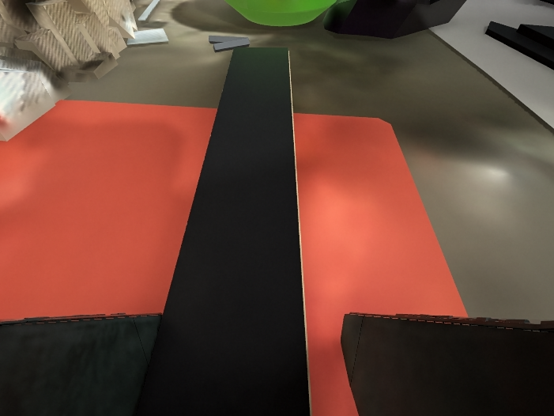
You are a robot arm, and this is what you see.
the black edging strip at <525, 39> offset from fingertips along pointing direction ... 8.7 inches
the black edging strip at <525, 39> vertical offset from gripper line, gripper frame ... up by 4.0 inches
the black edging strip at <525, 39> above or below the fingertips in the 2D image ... above
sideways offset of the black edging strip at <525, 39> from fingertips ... right by 8.6 inches
